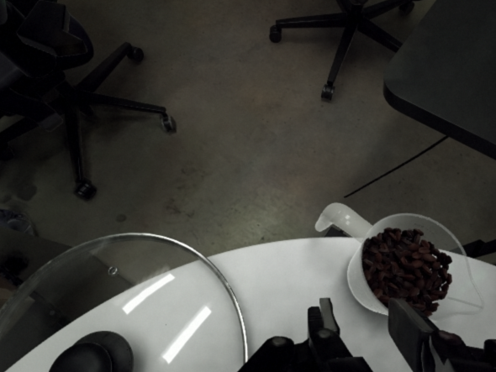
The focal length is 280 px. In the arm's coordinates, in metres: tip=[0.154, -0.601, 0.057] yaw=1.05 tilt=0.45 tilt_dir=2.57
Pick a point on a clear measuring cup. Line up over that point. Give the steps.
Clear measuring cup: pixel (460, 295)
Where the gripper would land: (328, 313)
Gap right in the image ≈ 0.090 m
Gap up in the image ≈ 0.015 m
Image right, in the arm's axes = (cos(yaw), sin(yaw)) = (cos(1.05), sin(1.05)) = (0.498, 0.867)
Image up, in the arm's axes = (-sin(yaw), cos(yaw)) = (-0.867, 0.498)
Move = gap right × image right + gap up × image up = 0.090 × (0.498, 0.867) + 0.015 × (-0.867, 0.498) = (0.032, 0.086) m
Goal = tip + move = (0.154, -0.601) + (0.032, 0.086) = (0.186, -0.515) m
Distance to move = √(0.032² + 0.086²) = 0.092 m
Lined up before moving (within 0.02 m)? 0.092 ≥ 0.02, so no
